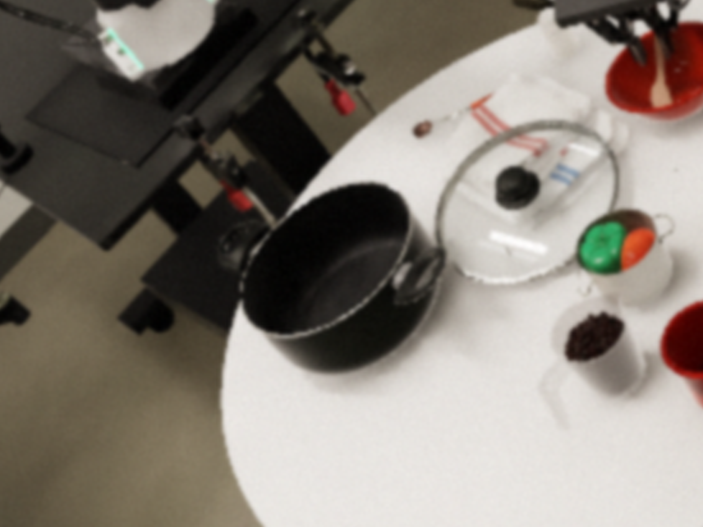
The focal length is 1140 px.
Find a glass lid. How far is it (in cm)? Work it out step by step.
Position in the image: (512, 208)
Opposite edges: (457, 272), (596, 133)
Apparent size = √((596 − 457)² + (272 − 133)²) = 197 px
Real size ≈ 24.7 cm
Depth = focal length × real size / apparent size = 1140 × 24.7 / 197 = 142.9 cm
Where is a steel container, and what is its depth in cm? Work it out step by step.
Position in the image: (645, 277)
Opposite edges: (575, 255), (671, 260)
Apparent size = √((671 − 575)² + (260 − 255)²) = 96 px
Real size ≈ 10.6 cm
Depth = focal length × real size / apparent size = 1140 × 10.6 / 96 = 125.9 cm
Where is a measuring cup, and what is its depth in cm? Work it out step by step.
Position in the image: (612, 367)
Opposite edges: (536, 387), (631, 330)
Apparent size = √((631 − 536)² + (387 − 330)²) = 111 px
Real size ≈ 11.0 cm
Depth = focal length × real size / apparent size = 1140 × 11.0 / 111 = 113.0 cm
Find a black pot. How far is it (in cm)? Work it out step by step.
Position in the image: (354, 254)
Opposite edges: (248, 322), (429, 236)
Apparent size = √((429 − 248)² + (322 − 236)²) = 200 px
Real size ≈ 25.2 cm
Depth = focal length × real size / apparent size = 1140 × 25.2 / 200 = 143.6 cm
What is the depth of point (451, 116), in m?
1.657
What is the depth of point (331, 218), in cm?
151.4
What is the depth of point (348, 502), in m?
1.259
